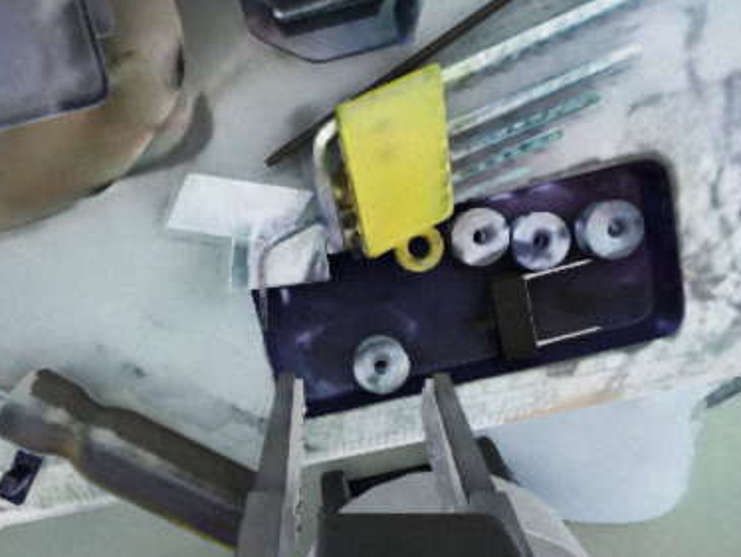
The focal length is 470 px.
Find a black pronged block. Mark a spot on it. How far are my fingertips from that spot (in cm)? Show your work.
Where the fingertips would meet: at (363, 397), depth ≈ 13.7 cm
Black pronged block: at (518, 343), depth ≈ 18.6 cm
Forward = object depth - fingertip depth = 18.6 - 13.7 = 4.9 cm
Right of the fingertips ≈ 6.5 cm
Down from the fingertips ≈ -0.9 cm
Distance = √(forward² + right² + down²) = √(4.9² + 6.5² + (-0.9)²) = 8.2 cm
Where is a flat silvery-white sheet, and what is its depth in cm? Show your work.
Pixel: (199, 203)
Edge pixels: (178, 195), (271, 241)
Apparent span = √((271 - 178)² + (241 - 195)²) = 104 px
Real span ≈ 3.7 cm
Distance from the camera = focal length × real span / apparent span = 470 × 3.7 / 104 = 16.7 cm
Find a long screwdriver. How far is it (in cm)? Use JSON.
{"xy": [177, 470], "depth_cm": 16.1}
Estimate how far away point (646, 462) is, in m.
0.976
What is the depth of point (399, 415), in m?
0.185
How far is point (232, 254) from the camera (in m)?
0.173
